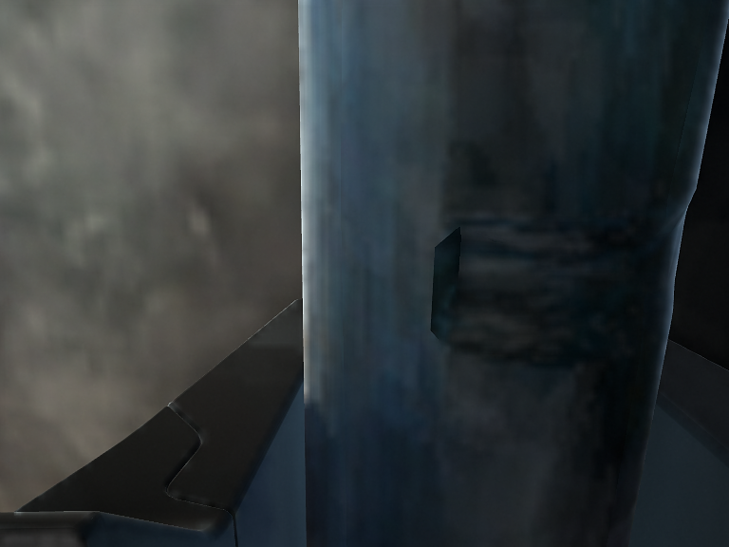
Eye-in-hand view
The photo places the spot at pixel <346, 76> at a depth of 2 inches.
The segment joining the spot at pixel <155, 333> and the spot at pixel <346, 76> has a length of 5 inches.
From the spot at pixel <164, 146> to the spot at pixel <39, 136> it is 1 inch.
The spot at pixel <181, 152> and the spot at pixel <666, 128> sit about 5 inches from each other.
